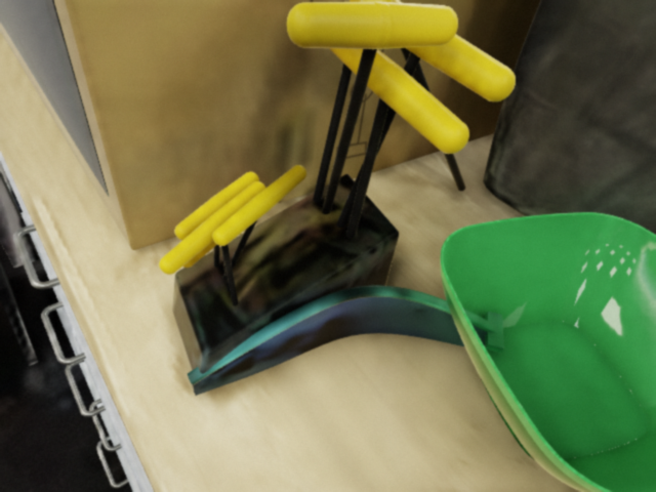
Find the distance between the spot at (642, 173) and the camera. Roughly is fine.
38 centimeters
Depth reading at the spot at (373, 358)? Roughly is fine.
35 centimeters
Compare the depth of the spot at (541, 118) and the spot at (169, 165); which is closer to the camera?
the spot at (169, 165)
